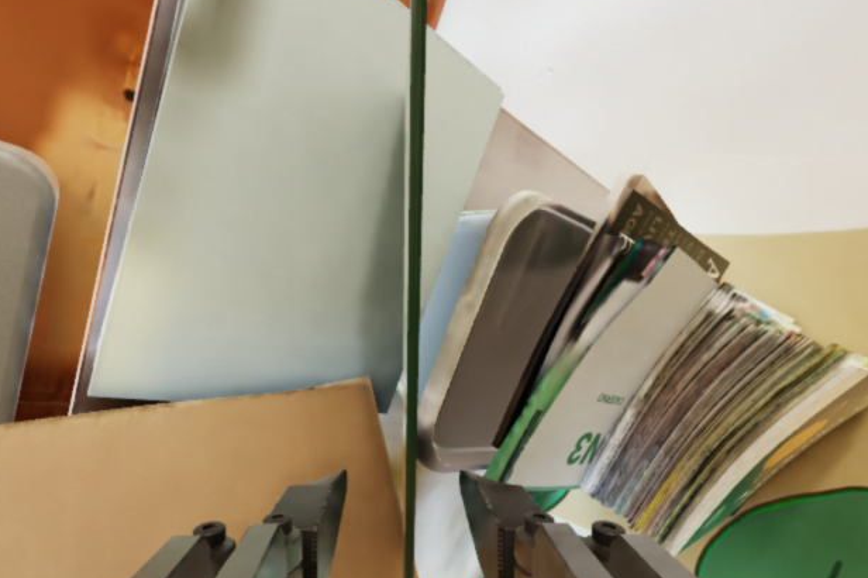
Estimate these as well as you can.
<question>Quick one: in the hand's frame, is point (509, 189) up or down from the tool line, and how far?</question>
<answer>19.2 cm up</answer>
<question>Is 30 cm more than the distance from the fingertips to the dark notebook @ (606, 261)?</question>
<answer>Yes</answer>
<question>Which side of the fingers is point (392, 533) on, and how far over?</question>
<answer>0.5 cm left</answer>
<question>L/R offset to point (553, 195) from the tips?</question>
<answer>17.0 cm right</answer>
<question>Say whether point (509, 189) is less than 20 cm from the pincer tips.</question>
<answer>No</answer>
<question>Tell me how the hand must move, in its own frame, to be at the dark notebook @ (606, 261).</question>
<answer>13.8 cm right, 9.8 cm up, 13.2 cm forward</answer>
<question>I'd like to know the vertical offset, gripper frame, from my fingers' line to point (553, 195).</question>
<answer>19.9 cm up</answer>
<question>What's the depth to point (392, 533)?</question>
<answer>28.7 cm</answer>
